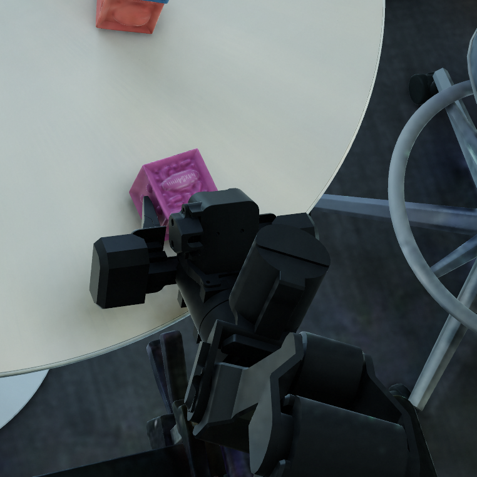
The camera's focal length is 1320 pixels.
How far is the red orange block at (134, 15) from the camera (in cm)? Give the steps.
Physical size ≈ 6.1 cm
Edge pixels: (96, 11), (158, 18)
Size in the image = sqrt((158 - 96)^2 + (18 - 11)^2) = 62 px
Distance = focal length * physical size / size in the image = 1320 * 6.1 / 62 = 129.9 cm
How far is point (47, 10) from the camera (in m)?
1.23
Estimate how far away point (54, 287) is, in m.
1.13
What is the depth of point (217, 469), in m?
1.10
